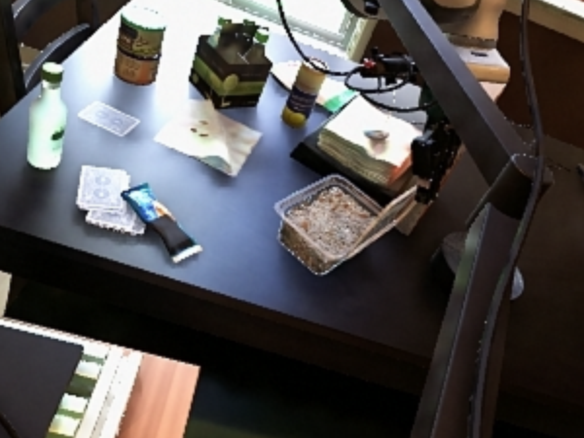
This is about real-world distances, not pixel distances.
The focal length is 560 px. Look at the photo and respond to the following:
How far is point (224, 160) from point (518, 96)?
1565 mm

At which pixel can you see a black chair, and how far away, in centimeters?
(4, 43), 90.7 centimeters

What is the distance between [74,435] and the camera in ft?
1.965

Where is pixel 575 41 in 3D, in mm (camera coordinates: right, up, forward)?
(1039, 652, 1961)

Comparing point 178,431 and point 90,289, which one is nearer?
point 178,431

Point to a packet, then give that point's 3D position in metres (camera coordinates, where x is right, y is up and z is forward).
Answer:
(174, 244), at (-0.167, -0.032, 0.822)

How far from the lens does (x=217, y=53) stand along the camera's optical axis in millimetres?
1084

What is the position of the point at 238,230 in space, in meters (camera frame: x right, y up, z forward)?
(-0.083, -0.015, 0.903)

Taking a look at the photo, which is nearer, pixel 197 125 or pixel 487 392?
pixel 487 392

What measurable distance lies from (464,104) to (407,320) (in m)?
0.605

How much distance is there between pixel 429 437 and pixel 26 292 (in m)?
1.020

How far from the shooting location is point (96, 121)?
0.982 m

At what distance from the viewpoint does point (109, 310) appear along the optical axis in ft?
3.547

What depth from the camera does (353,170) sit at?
108.7cm

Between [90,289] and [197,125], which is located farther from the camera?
[197,125]

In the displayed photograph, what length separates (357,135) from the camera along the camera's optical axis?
1078 millimetres

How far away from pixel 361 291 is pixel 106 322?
48.2 cm

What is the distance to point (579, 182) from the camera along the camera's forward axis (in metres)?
1.452

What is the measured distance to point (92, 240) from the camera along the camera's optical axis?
0.796 m
